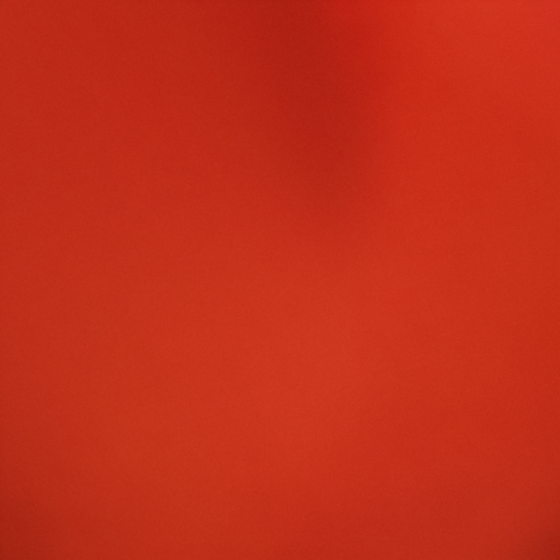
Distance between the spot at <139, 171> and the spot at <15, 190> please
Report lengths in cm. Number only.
1.9
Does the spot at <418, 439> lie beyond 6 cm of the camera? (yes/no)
yes
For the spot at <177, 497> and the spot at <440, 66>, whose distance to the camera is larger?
spot at <440, 66>
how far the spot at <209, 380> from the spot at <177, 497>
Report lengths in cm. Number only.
1.5
